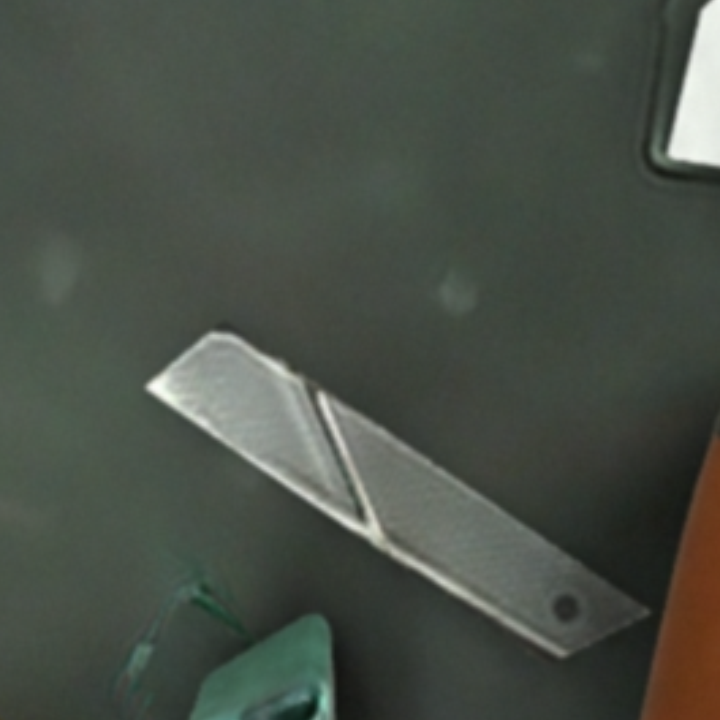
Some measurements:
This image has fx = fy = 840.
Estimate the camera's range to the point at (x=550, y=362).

It's 5.8 in away.

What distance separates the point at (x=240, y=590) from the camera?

Close to 5.9 in.

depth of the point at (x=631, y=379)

5.8 in or so.

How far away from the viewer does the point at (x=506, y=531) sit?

That's 5.8 in.

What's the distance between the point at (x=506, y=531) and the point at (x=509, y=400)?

Estimated: 0.9 in.

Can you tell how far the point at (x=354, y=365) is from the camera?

Its depth is about 5.8 in.

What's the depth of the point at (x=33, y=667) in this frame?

Estimated at 5.9 in.

